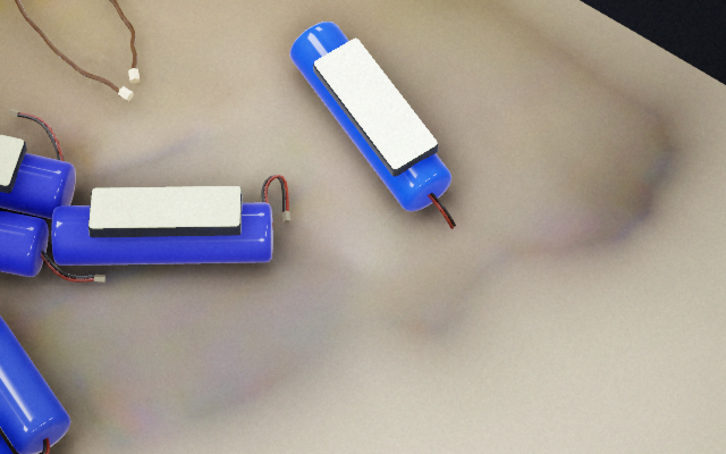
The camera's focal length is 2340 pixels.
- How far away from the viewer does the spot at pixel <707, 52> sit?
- 97.3 cm
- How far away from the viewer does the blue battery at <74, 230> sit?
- 68.0 cm
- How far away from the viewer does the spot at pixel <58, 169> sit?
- 68.9 cm
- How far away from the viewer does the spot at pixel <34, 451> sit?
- 65.9 cm
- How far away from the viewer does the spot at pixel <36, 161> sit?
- 69.1 cm
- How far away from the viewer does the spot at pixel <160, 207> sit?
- 68.0 cm
